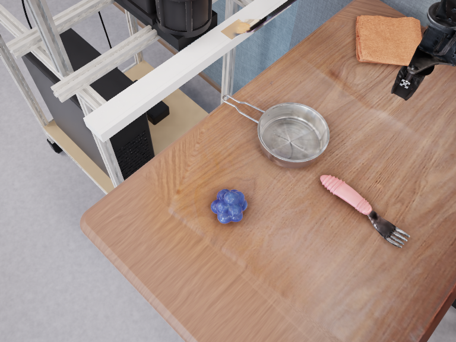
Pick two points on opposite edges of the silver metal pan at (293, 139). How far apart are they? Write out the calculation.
True size ≈ 8.4 cm
Edge pixels: (270, 160), (277, 103)
Apparent size = √((277 − 270)² + (160 − 103)²) = 57 px
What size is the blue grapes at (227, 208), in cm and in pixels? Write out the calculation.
True size ≈ 4.8 cm
Edge pixels: (221, 222), (237, 190)
Apparent size = √((237 − 221)² + (222 − 190)²) = 36 px
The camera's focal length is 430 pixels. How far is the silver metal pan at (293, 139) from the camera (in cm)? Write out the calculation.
Distance from the camera = focal length × true size / apparent size = 430 × 8.4 / 57 = 63.4 cm
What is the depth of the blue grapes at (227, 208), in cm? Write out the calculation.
Distance from the camera = focal length × true size / apparent size = 430 × 4.8 / 36 = 57.3 cm
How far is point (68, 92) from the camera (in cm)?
65.2
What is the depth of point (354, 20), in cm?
74.6
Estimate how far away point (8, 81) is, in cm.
145.5
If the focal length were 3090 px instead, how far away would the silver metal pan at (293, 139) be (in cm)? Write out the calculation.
Distance from the camera = focal length × true size / apparent size = 3090 × 8.4 / 57 = 455.4 cm
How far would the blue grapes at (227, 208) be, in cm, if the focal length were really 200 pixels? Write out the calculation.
Distance from the camera = focal length × true size / apparent size = 200 × 4.8 / 36 = 26.7 cm
